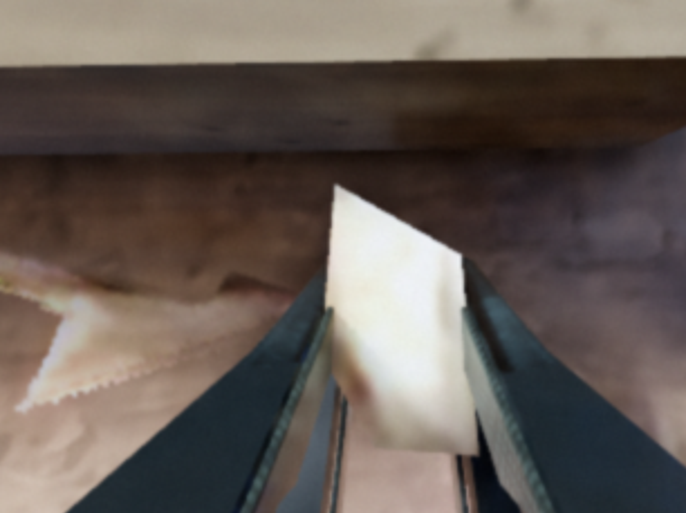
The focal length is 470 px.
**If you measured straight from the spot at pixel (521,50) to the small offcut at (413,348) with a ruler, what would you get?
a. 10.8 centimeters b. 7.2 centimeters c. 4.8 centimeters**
c

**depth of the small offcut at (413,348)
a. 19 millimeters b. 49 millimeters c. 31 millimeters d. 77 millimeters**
d

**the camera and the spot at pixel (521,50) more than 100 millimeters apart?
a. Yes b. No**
b

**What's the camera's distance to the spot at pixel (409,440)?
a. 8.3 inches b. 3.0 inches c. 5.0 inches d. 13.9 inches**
b

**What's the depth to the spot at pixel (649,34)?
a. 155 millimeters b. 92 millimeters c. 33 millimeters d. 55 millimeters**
d

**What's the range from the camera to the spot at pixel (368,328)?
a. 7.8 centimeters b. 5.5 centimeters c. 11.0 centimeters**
a

